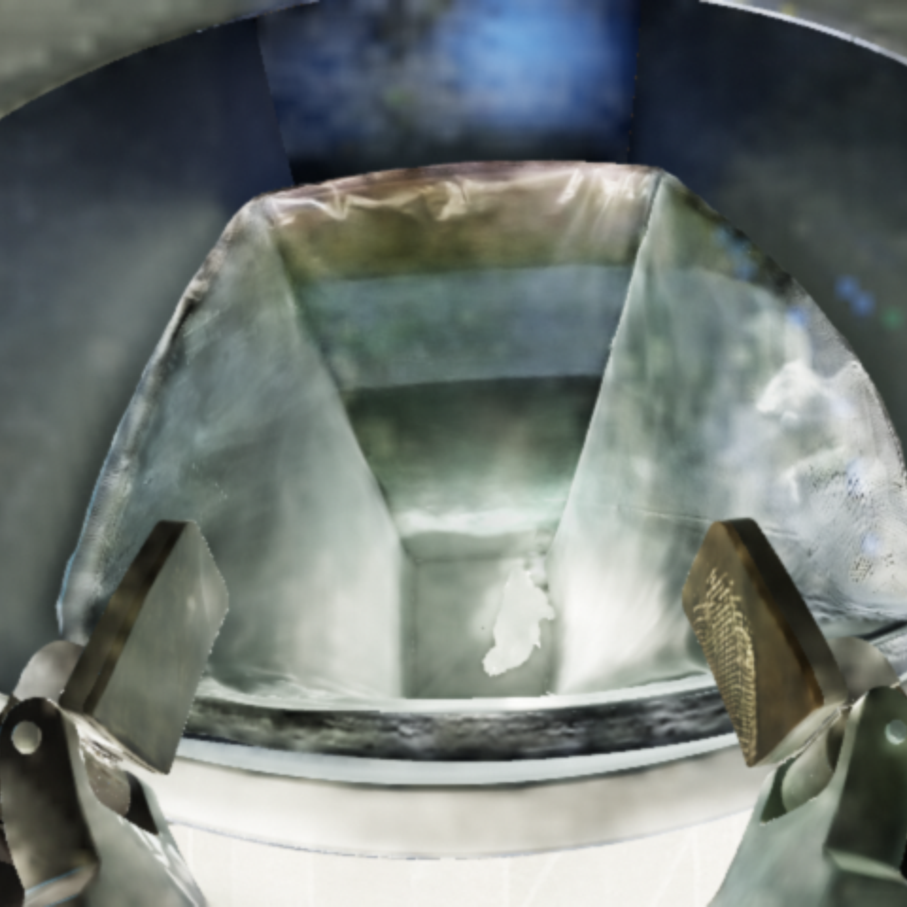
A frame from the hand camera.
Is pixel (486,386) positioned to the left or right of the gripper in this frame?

right

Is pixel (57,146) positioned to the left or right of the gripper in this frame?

left

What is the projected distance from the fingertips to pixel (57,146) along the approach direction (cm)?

~14.5 cm

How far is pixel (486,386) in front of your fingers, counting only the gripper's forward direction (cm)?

~40.9 cm

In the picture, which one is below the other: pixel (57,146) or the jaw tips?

the jaw tips

